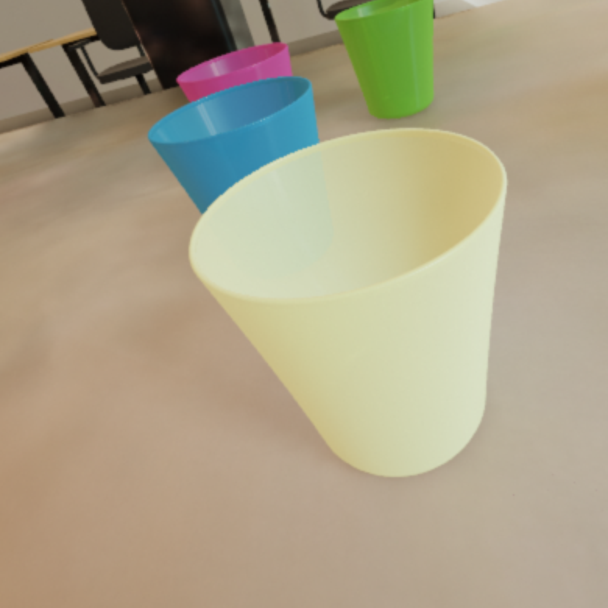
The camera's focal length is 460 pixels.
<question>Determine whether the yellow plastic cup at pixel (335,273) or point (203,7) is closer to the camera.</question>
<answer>Looks like the yellow plastic cup at pixel (335,273).</answer>
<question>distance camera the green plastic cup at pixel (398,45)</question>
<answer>About 31.1 cm.</answer>
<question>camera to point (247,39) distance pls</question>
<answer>I'd say 79.1 cm.</answer>
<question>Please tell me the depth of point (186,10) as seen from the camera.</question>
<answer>About 67.5 cm.</answer>
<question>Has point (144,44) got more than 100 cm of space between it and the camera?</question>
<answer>No</answer>
